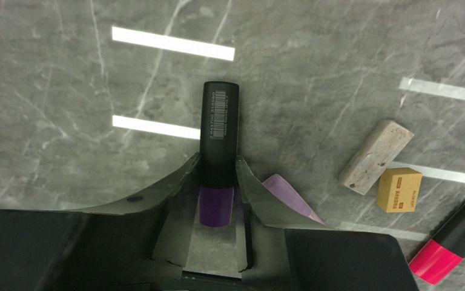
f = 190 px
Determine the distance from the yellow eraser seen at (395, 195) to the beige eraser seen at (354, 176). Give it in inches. roughly 1.4 in
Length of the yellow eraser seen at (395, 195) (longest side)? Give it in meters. I'd say 0.035 m.
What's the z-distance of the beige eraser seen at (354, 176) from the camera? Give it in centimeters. Around 14.2 cm.
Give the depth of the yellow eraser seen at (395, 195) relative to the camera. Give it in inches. It's 5.7 in away.
